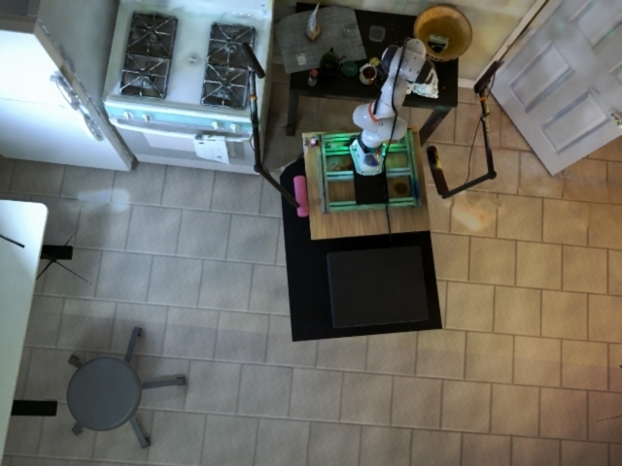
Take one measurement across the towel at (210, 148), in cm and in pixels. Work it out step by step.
Actual span ≈ 18.6 cm
Opposite edges: (194, 147), (228, 150)
Span in pixels = √((228 − 194)² + (150 − 147)²) = 34 px
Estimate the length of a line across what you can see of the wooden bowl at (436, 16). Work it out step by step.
Actual span ≈ 31.1 cm
Opposite edges: (427, 7), (459, 56)
Span in pixels = √((459 − 427)² + (56 − 7)²) = 59 px
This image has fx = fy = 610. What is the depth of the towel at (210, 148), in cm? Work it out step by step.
Distance = focal length × actual span ÷ span in pixels = 610 × 18.6 ÷ 34 = 333.7 cm
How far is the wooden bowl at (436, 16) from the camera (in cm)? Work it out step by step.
Distance = focal length × actual span ÷ span in pixels = 610 × 31.1 ÷ 59 = 321.5 cm
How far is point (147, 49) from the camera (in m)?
2.97
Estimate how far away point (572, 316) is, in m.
3.85
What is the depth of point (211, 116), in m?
2.97
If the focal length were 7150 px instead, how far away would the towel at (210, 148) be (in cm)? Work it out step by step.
Distance = focal length × actual span ÷ span in pixels = 7150 × 18.6 ÷ 34 = 3911.5 cm
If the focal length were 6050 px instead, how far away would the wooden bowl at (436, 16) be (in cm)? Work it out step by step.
Distance = focal length × actual span ÷ span in pixels = 6050 × 31.1 ÷ 59 = 3189.1 cm
